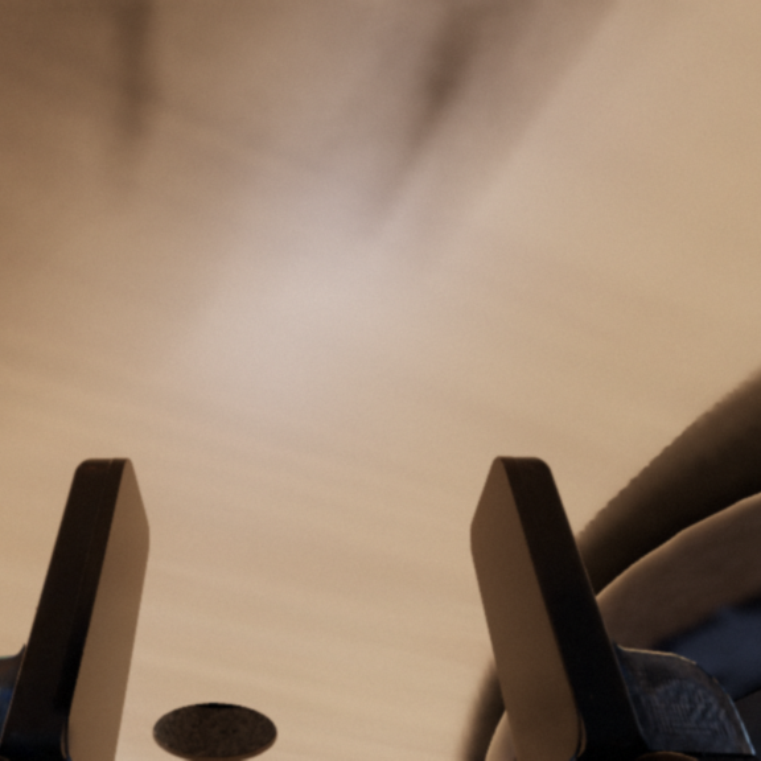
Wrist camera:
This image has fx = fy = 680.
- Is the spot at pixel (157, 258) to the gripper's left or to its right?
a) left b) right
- a
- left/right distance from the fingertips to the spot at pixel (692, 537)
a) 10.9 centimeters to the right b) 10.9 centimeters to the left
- a
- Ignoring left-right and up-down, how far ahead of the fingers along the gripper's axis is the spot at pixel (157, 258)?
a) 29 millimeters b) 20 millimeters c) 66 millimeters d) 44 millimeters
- c
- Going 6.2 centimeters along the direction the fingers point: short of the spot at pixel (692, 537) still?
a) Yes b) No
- b
